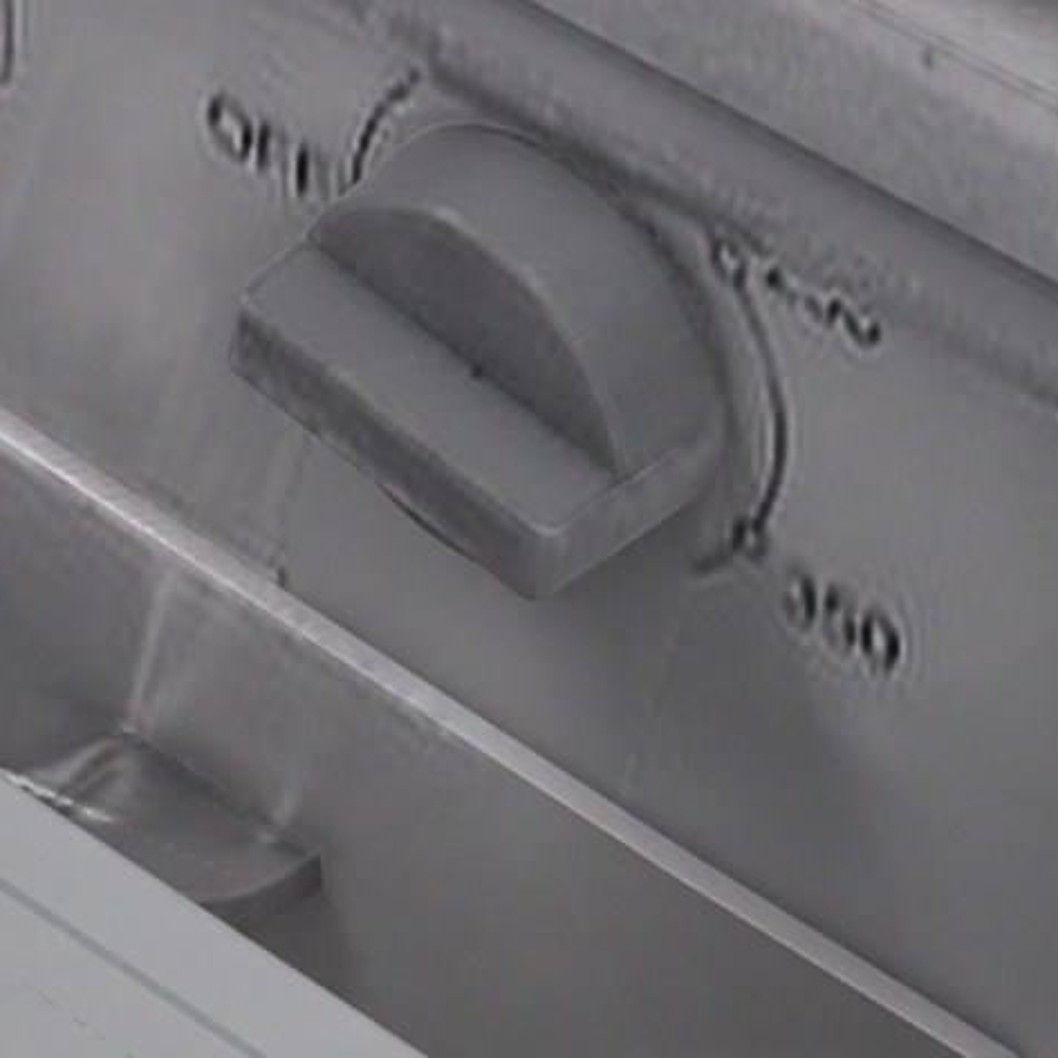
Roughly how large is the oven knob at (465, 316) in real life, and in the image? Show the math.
Actual span ≈ 4.1 cm
Edge pixels: (331, 205), (689, 502)
Apparent span = √((689 − 331)² + (502 − 205)²) = 465 px
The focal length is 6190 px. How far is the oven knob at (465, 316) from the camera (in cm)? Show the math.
Distance = focal length × actual span ÷ apparent span = 6190 × 4.1 ÷ 465 = 54.6 cm
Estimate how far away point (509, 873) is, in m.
0.607
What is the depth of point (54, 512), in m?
0.630
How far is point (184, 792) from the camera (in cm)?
63.6
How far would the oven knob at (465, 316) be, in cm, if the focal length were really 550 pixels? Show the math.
Distance = focal length × actual span ÷ apparent span = 550 × 4.1 ÷ 465 = 4.8 cm
